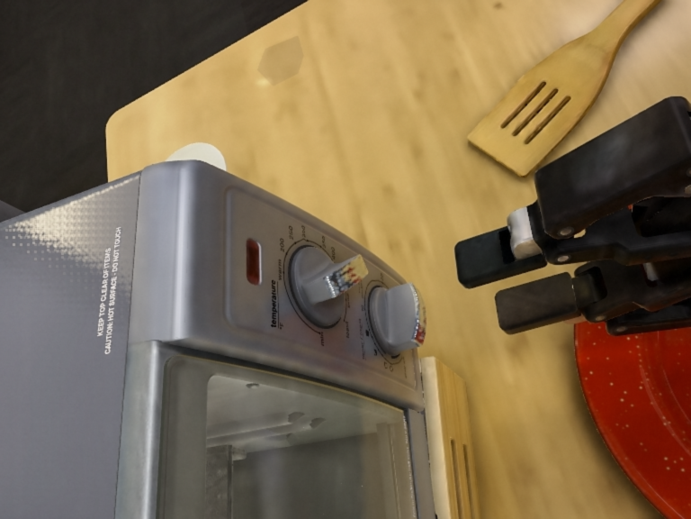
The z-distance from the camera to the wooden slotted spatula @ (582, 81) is 18.0 in.
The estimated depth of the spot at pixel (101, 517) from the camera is 8.0 in.
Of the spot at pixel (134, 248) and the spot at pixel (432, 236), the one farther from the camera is the spot at pixel (432, 236).
